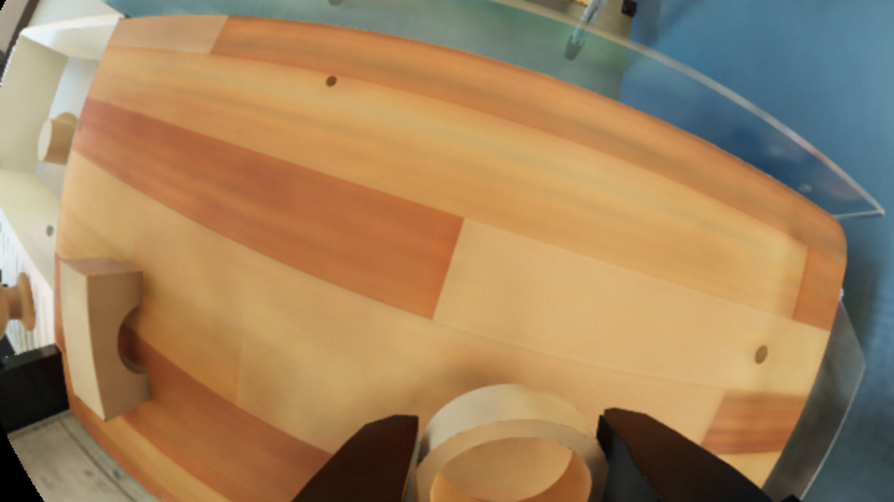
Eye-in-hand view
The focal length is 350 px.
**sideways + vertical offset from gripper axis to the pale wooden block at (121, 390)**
146 mm left, 11 mm down.

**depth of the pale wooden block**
78 mm.

